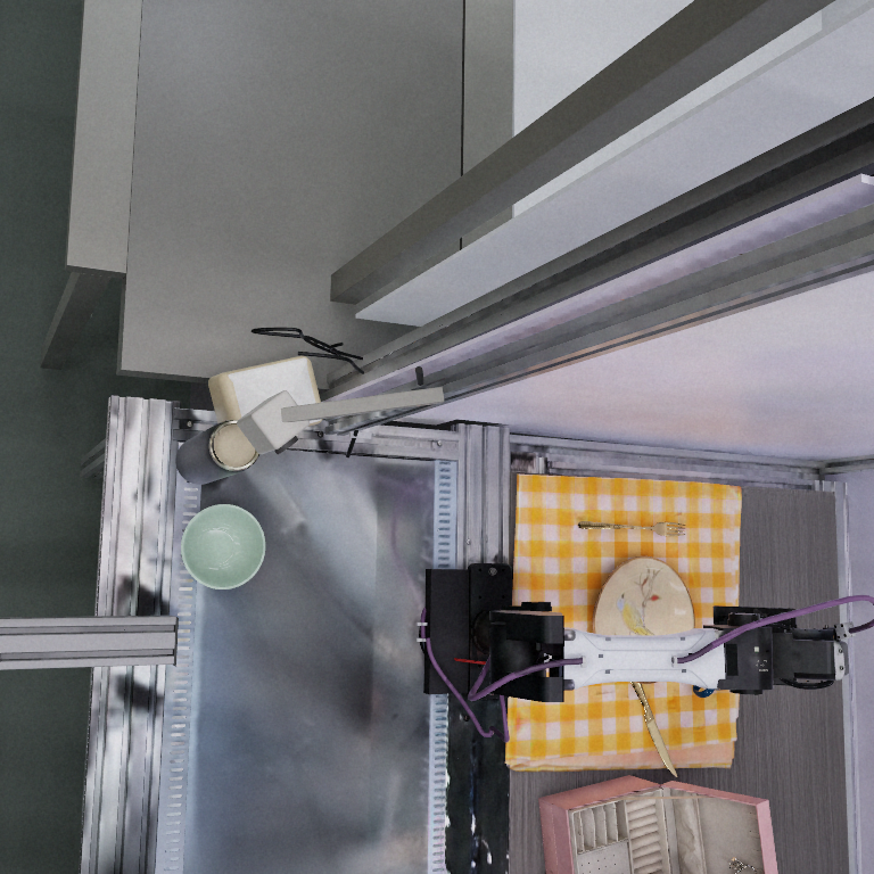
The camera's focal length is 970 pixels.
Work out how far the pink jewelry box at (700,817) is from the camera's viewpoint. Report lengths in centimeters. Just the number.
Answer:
145
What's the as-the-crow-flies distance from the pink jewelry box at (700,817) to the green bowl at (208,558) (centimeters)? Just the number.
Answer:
82
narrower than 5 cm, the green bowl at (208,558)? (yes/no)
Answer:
no
